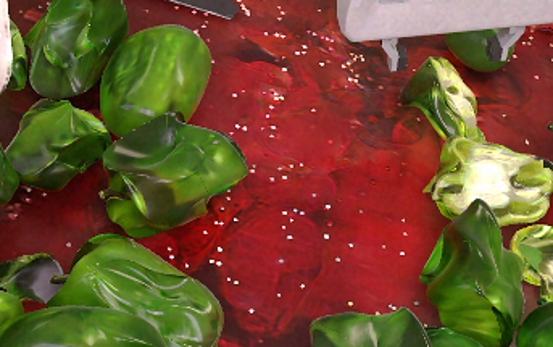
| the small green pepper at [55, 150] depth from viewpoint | 745mm |
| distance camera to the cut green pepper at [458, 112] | 874mm |
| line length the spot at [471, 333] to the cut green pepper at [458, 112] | 226mm |
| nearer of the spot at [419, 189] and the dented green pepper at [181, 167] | the dented green pepper at [181, 167] |
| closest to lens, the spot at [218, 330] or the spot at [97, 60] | the spot at [218, 330] |
